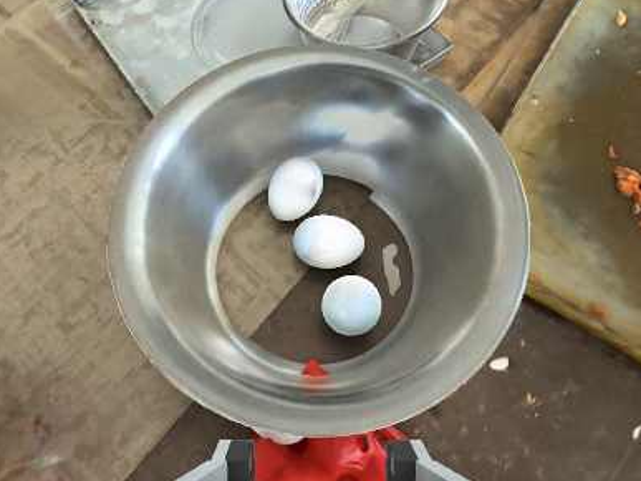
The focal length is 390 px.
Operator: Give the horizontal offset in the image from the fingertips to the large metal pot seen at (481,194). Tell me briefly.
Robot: 104mm to the right.
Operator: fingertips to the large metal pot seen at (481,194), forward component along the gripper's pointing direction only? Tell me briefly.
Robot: 85mm.
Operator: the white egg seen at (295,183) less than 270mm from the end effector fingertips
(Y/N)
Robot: Y
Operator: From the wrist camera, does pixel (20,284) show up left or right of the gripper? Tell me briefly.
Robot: Left!
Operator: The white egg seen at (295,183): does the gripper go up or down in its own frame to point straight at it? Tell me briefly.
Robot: Go up.
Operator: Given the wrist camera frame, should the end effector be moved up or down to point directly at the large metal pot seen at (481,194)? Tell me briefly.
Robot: Up, toward the large metal pot seen at (481,194).
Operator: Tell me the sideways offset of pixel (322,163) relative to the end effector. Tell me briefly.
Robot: 7mm to the right, approximately.
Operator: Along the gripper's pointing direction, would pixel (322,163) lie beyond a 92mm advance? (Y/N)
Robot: Y
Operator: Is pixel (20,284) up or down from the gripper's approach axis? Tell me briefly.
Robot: The gripper should go up.
